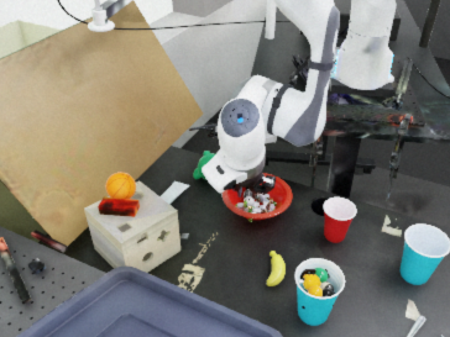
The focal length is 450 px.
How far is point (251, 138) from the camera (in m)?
0.79
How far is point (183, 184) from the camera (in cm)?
122.4
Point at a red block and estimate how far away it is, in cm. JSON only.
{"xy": [129, 210], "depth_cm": 92.9}
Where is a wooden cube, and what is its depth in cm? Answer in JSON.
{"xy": [140, 252], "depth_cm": 93.7}
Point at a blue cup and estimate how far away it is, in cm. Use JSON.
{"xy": [313, 310], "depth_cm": 86.1}
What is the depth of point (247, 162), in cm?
85.9
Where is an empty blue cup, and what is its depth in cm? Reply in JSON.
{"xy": [416, 272], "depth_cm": 97.0}
